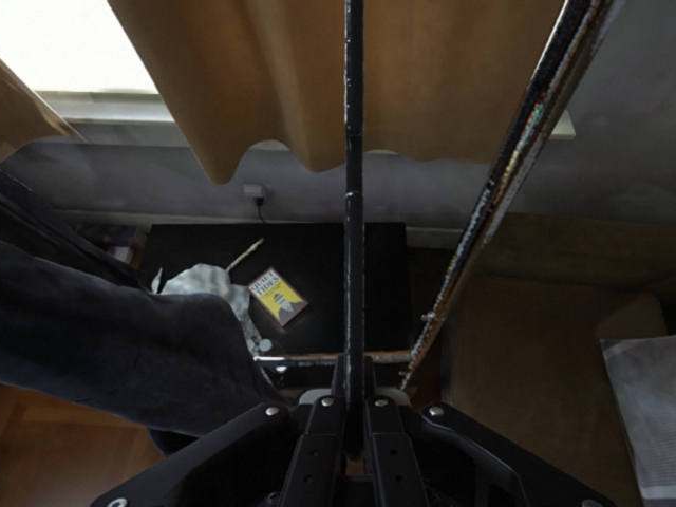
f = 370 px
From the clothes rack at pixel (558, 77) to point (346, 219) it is 0.13 m.
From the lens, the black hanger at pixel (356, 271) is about 0.13 m away.
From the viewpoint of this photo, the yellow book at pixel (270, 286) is 1.19 m away.
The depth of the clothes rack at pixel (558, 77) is 0.17 m.
